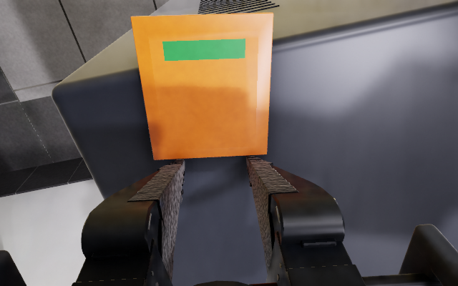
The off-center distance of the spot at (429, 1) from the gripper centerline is 4 in to the right.
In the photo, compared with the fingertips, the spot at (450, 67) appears higher.
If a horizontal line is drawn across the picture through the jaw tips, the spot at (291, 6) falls above it.
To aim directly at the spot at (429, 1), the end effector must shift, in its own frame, up.
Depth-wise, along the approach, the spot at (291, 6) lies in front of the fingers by 4 in.
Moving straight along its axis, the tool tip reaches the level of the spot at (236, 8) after 6 in.
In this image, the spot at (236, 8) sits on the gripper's right.
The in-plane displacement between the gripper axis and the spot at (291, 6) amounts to 2 in to the right and 3 in up.
